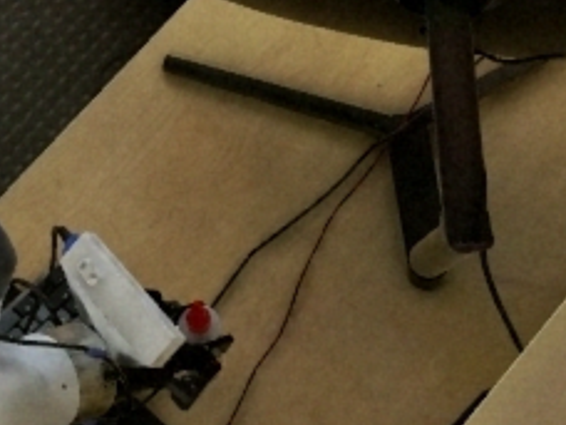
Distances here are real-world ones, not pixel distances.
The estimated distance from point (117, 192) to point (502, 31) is forty-six centimetres.
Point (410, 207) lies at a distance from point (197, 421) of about thirty-three centimetres.
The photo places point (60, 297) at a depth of one hundred seventy-five centimetres.
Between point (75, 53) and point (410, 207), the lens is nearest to point (410, 207).
